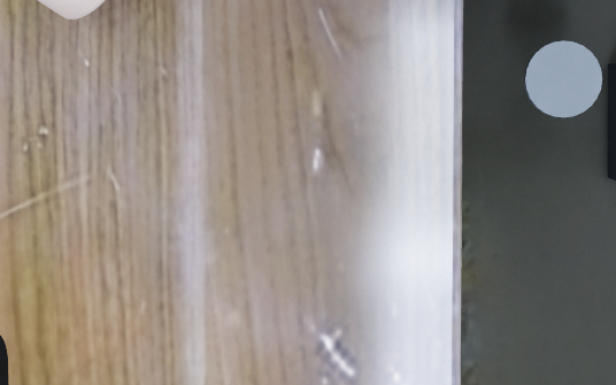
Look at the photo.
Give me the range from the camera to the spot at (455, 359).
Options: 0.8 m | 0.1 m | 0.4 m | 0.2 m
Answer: 0.4 m
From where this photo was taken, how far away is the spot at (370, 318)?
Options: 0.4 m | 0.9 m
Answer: 0.4 m
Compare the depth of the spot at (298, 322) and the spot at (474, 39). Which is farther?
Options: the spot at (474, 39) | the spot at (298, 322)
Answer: the spot at (474, 39)
